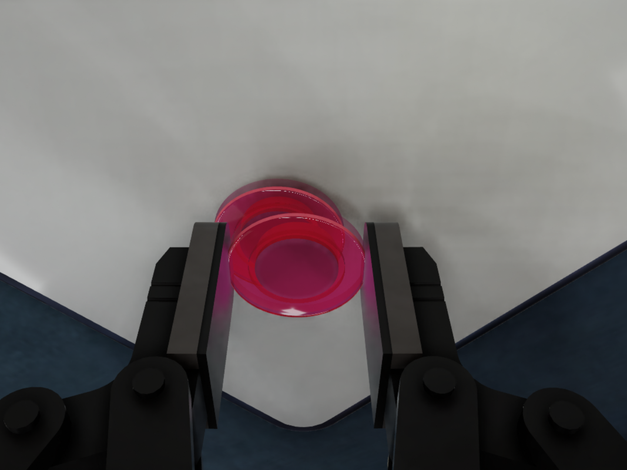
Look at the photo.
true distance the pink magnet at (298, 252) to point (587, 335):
4.0 inches
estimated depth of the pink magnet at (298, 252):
5.4 inches
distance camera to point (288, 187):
5.6 inches
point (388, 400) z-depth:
4.6 inches
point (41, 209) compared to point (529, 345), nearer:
Point (41, 209)
